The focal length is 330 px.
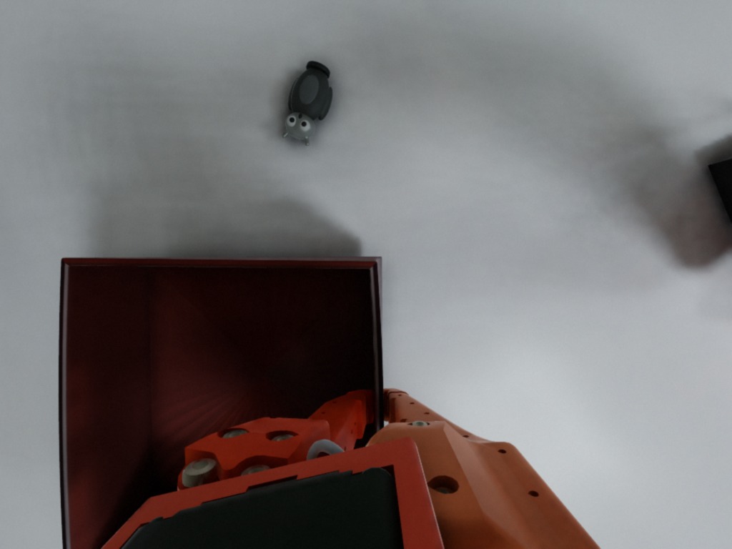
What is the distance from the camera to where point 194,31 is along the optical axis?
18.1cm

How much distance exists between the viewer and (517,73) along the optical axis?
185 mm

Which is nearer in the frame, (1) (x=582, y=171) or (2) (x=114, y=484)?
(2) (x=114, y=484)

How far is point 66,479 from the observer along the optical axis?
0.116 metres

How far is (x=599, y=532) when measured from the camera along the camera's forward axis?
192 mm

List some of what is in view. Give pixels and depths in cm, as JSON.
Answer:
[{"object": "grey figurine", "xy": [310, 88], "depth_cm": 17.1}]

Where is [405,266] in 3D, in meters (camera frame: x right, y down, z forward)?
(0.023, -0.005, 0.186)

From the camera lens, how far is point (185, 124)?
0.182m

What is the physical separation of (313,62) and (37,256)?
7.31 inches

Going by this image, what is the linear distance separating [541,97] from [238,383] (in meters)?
0.228

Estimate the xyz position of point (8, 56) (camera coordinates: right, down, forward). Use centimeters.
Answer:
(-19.6, -11.9, 17.9)

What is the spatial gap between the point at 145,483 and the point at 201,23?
0.243 metres

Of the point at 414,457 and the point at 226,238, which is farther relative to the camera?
the point at 226,238

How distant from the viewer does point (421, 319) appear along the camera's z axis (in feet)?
0.614

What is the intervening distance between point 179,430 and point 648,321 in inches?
10.48

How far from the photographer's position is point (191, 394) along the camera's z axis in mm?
167

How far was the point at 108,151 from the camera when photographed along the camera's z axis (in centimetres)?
18.1
